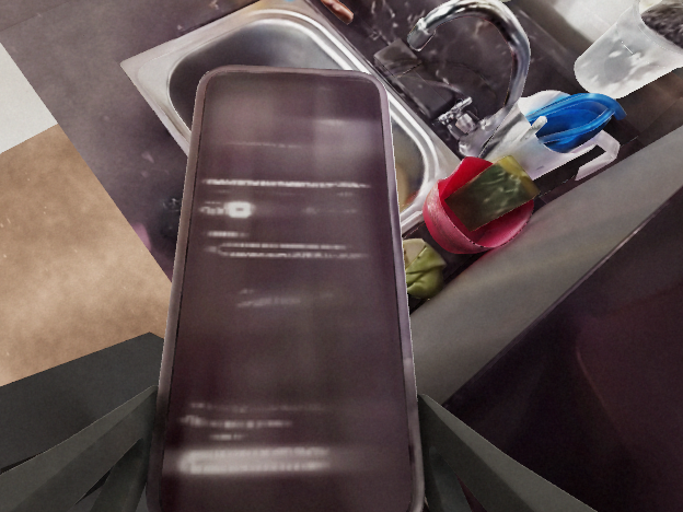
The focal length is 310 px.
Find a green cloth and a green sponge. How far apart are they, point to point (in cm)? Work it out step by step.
Green cloth: at (417, 274), depth ≈ 43.8 cm
Green sponge: at (496, 183), depth ≈ 42.8 cm
Offset across the image ≈ 16.2 cm
Depth offset = 43.8 − 42.8 = 1.0 cm
Straight-line distance = √(offset across the image² + depth offset²) = √(16.2² + 1.0²) = 16.2 cm
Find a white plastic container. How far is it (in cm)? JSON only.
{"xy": [511, 130], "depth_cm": 40.7}
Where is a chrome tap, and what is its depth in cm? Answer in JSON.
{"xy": [514, 41], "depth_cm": 34.6}
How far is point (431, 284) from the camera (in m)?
0.442
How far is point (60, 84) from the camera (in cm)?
53.3
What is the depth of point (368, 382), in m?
0.100
